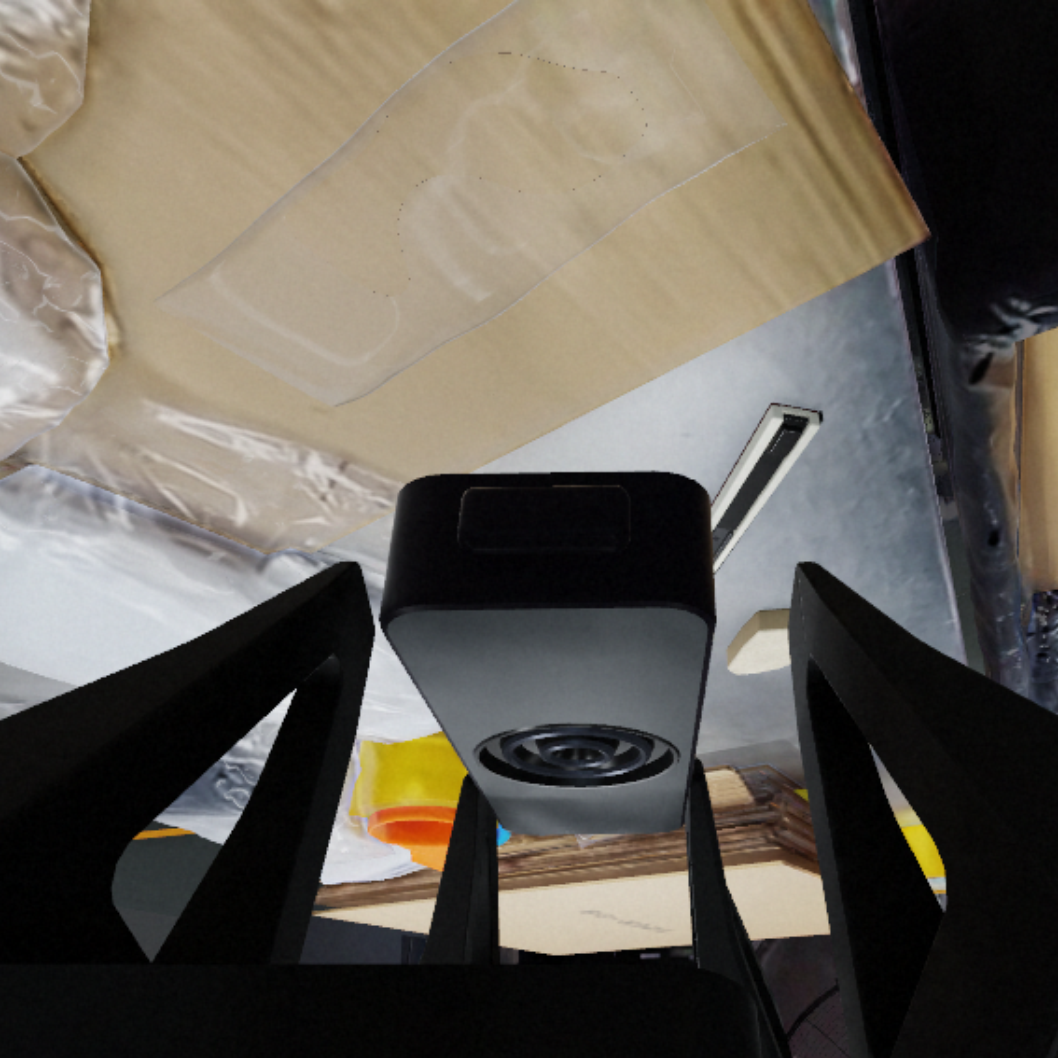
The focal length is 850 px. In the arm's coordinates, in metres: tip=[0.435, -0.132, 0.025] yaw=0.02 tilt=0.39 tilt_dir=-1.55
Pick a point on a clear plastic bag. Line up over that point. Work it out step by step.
Clear plastic bag: at (529, 101)
Going straight down, the gripper lands at: (601, 130)
Error right in the image ~ -0.016 m
Error up in the image ~ 0.006 m
Image right, in the arm's axes = (cos(yaw), sin(yaw)) = (cos(0.02), sin(0.02)) = (1.000, 0.020)
Image up, in the arm's axes = (-sin(yaw), cos(yaw)) = (-0.020, 1.000)
Move = error right * image right + error up * image up = -0.016 * (1.000, 0.020) + 0.006 * (-0.020, 1.000) = (-0.016, 0.006) m
Goal = tip + move = (0.435, -0.132) + (-0.016, 0.006) = (0.419, -0.126) m
Length of the move = sqrt((-0.016)**2 + 0.006**2) = 0.017 m
Lined up before moving (within 0.02 m)? 0.017 < 0.02, so yes
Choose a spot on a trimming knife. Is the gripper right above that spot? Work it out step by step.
Trimming knife: at (775, 446)
Going straight down, the gripper lands at: (601, 130)
Error right in the image ~ 0.060 m
Error up in the image ~ -0.139 m
Image right, in the arm's axes = (cos(yaw), sin(yaw)) = (cos(0.02), sin(0.02)) = (1.000, 0.020)
Image up, in the arm's axes = (-sin(yaw), cos(yaw)) = (-0.020, 1.000)
Move = error right * image right + error up * image up = 0.060 * (1.000, 0.020) + (-0.139) * (-0.020, 1.000) = (0.063, -0.138) m
Goal = tip + move = (0.435, -0.132) + (0.063, -0.138) = (0.498, -0.270) m
Length of the move = sqrt(0.063**2 + (-0.138)**2) = 0.152 m
Lined up (within 0.02 m)? 0.152 >= 0.02, so no
